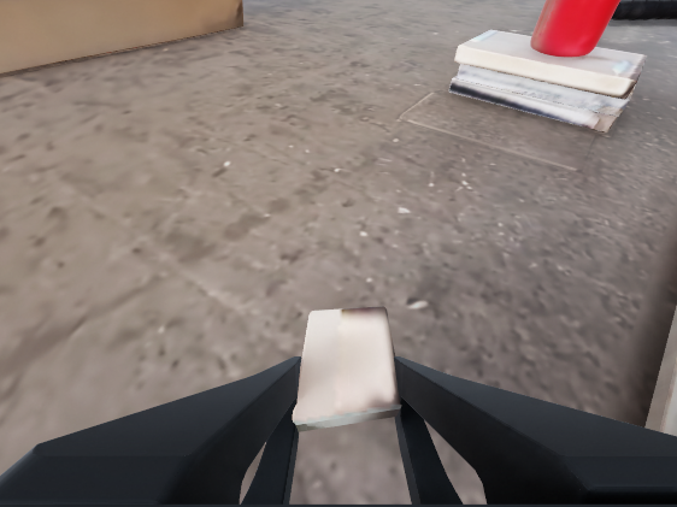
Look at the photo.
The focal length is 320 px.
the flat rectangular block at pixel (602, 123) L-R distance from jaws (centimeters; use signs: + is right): 24.0
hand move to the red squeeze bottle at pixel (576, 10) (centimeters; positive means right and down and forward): (20.0, -20.9, 21.6)
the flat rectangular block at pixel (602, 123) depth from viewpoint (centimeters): 29.0
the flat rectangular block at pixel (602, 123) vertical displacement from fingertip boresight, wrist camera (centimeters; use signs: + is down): -12.0
